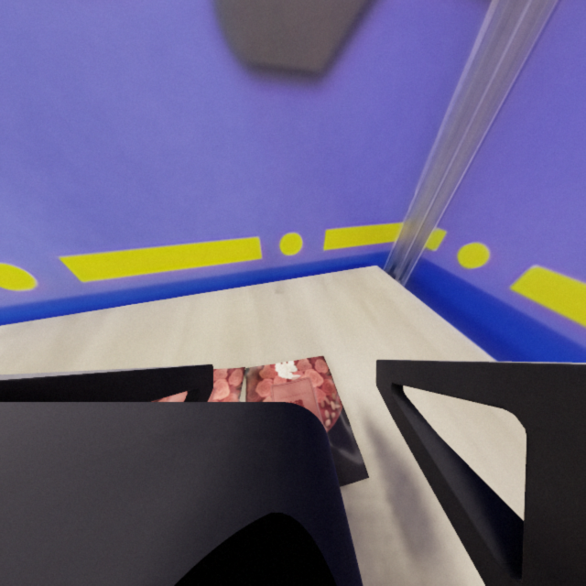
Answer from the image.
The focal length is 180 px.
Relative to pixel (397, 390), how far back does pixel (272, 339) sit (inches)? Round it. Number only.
5
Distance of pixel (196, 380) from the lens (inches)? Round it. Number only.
3
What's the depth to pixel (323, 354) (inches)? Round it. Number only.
7
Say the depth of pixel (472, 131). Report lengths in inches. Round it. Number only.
8
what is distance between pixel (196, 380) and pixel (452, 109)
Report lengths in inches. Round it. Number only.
14
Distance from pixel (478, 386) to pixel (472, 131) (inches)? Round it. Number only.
12
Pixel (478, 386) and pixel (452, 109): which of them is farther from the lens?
pixel (452, 109)
